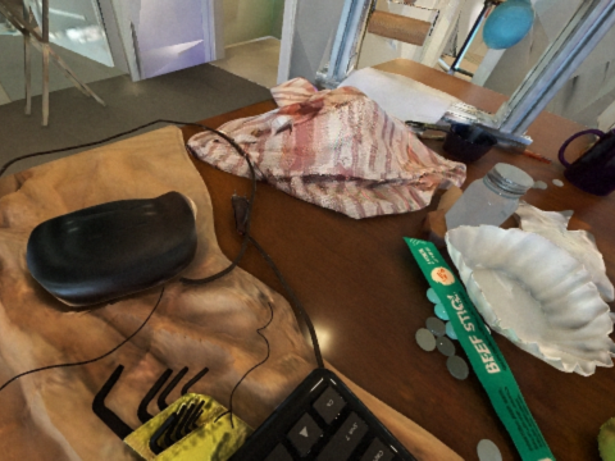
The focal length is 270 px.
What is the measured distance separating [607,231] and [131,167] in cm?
74.2

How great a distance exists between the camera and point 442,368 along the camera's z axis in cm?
26.4

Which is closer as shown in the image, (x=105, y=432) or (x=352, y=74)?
(x=105, y=432)

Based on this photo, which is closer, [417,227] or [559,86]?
[417,227]

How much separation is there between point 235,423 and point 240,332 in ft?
0.217

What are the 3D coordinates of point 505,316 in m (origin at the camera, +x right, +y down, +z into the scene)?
(0.217, 0.096, 0.316)

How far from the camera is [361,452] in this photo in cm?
17.6

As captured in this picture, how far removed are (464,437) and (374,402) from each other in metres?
0.079

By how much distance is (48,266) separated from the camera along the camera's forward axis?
200 mm

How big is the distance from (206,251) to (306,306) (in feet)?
0.389

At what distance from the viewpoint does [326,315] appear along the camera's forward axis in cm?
27.5

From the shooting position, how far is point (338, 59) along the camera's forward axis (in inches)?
23.79

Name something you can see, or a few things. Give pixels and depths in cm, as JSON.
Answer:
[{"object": "striped cloth", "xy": [364, 170], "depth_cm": 41.3}, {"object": "green packaging", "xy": [454, 305], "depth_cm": 28.9}]

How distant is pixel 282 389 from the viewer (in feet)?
0.664

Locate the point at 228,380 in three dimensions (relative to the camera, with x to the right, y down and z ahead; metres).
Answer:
(-0.061, 0.114, 0.202)

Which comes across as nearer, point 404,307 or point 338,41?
point 404,307

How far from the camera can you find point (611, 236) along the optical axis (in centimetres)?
47.0

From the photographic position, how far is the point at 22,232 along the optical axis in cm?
24.4
